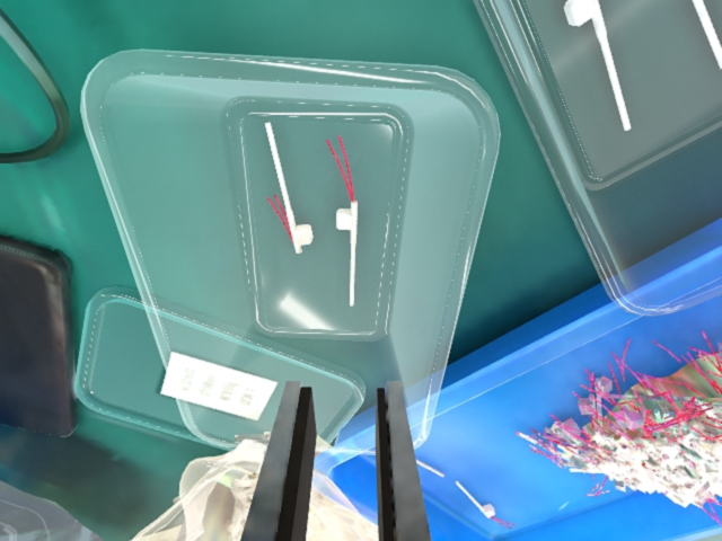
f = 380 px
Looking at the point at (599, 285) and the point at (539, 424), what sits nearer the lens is the point at (599, 285).
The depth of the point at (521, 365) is 0.19 m.
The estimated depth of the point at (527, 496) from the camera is 0.32 m.
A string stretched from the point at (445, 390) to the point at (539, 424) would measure 0.11 m.
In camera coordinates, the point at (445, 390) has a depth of 0.20 m.
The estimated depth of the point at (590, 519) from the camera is 0.33 m.
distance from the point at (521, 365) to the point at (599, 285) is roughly 0.06 m
